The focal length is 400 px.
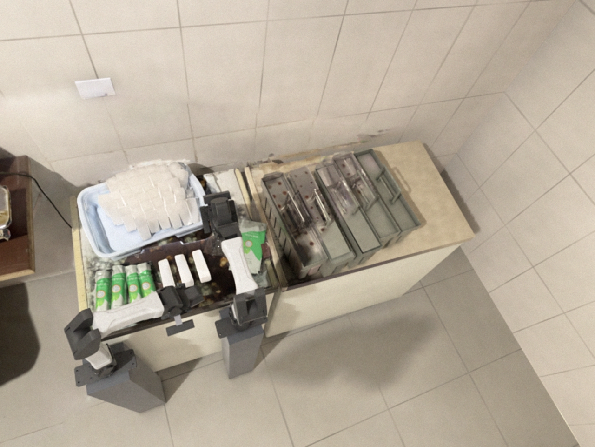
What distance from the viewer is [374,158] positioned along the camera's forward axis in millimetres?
1850

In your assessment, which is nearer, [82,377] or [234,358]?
[82,377]

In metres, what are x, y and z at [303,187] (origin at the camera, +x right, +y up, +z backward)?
(0.026, 0.148, -1.630)

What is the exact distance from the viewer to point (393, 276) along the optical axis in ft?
6.996

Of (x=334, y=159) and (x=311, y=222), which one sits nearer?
(x=311, y=222)

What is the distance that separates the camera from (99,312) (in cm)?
107.9

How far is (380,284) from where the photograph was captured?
7.191 feet

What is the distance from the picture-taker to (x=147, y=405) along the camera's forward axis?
2040 millimetres

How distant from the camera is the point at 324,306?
221.2 centimetres

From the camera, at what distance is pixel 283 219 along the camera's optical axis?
161.6 centimetres

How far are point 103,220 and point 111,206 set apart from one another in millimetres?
145

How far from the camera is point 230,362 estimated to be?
182.9 centimetres

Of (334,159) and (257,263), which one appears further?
(334,159)

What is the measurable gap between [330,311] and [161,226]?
117.5 centimetres

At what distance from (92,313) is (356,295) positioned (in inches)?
58.08

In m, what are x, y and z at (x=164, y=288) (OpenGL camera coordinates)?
(-0.402, -0.198, -1.204)

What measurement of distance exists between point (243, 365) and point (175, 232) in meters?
0.865
